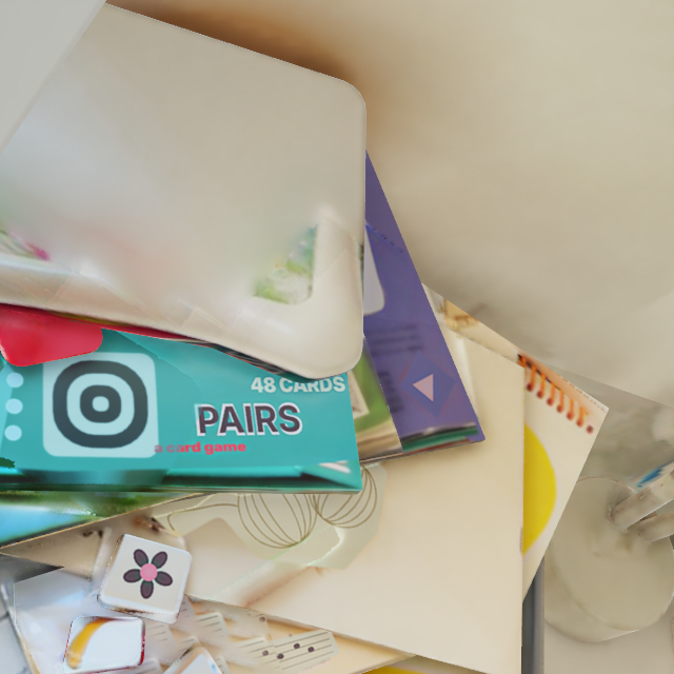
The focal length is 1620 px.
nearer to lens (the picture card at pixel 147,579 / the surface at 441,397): the picture card at pixel 147,579
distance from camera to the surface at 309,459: 70.0 cm
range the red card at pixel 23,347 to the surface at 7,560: 8.7 cm
